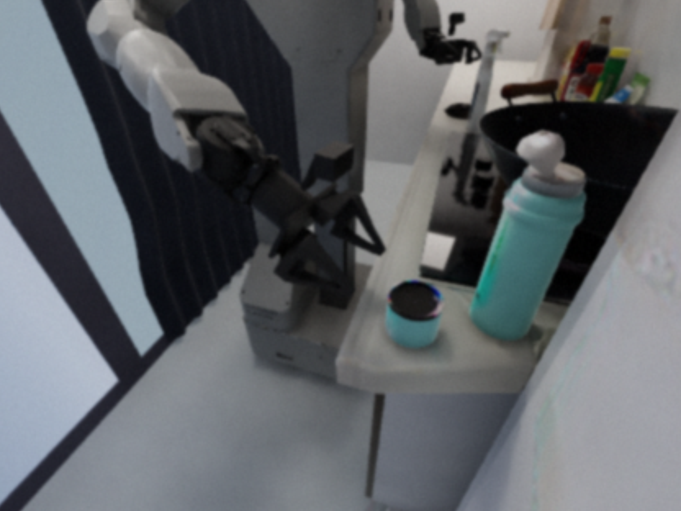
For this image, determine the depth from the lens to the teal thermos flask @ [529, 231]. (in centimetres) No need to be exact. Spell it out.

thirty-one centimetres

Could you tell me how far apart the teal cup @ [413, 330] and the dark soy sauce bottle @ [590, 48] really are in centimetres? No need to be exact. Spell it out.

one hundred forty-four centimetres

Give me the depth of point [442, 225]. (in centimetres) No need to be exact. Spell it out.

fifty-nine centimetres

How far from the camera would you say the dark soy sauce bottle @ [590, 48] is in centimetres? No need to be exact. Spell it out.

one hundred twenty centimetres

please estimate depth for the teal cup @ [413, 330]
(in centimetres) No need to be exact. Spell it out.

thirty-six centimetres

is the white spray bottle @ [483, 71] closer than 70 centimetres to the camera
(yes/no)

no

